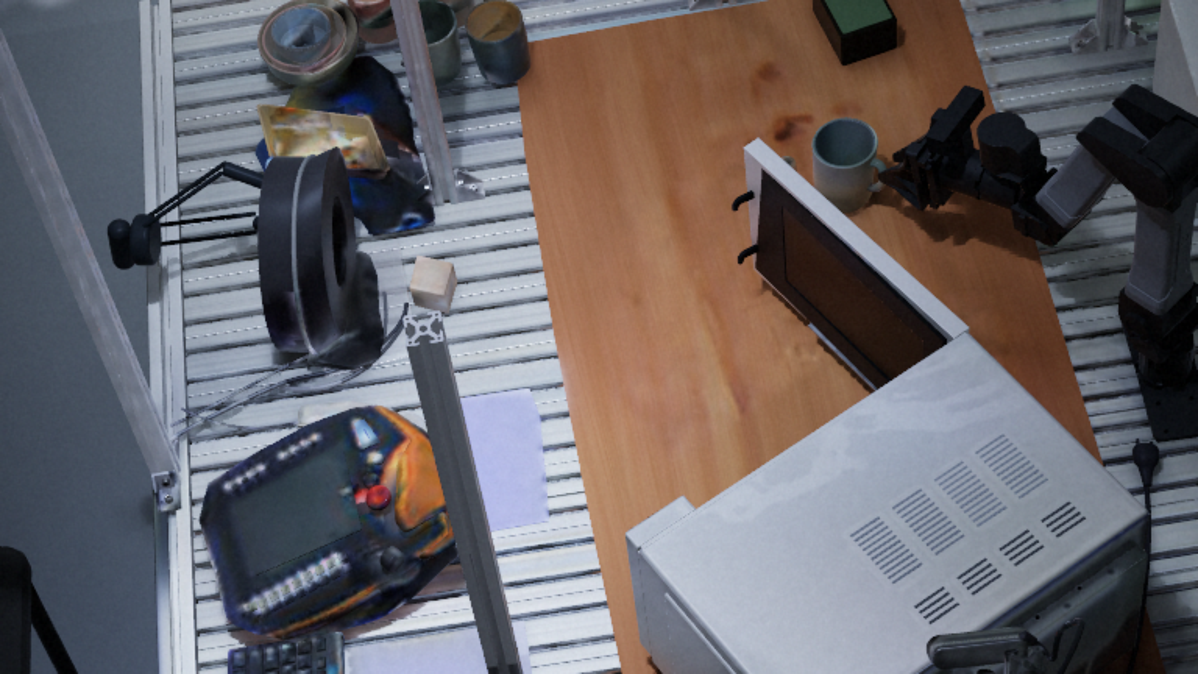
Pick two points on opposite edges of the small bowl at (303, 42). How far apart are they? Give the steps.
Physical span ~ 8.2 cm
Edges: (271, 35), (330, 35)
Apparent span = 330 - 271 = 59 px
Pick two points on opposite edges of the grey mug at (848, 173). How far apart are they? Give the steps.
Physical span ~ 11.7 cm
Edges: (841, 118), (854, 210)
Apparent span = sqrt((854 - 841)**2 + (210 - 118)**2) = 93 px
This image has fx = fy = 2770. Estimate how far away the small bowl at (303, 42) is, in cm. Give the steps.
Depth = focal length * physical span / apparent span = 2770 * 8.2 / 59 = 385.0 cm
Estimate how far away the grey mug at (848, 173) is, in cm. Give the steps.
Depth = focal length * physical span / apparent span = 2770 * 11.7 / 93 = 348.5 cm
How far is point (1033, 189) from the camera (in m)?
3.24
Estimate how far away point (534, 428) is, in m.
3.33
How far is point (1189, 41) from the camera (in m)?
3.32
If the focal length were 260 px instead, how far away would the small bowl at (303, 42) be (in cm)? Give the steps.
Depth = focal length * physical span / apparent span = 260 * 8.2 / 59 = 36.1 cm
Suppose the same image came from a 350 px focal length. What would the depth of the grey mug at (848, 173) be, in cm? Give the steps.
Depth = focal length * physical span / apparent span = 350 * 11.7 / 93 = 44.0 cm
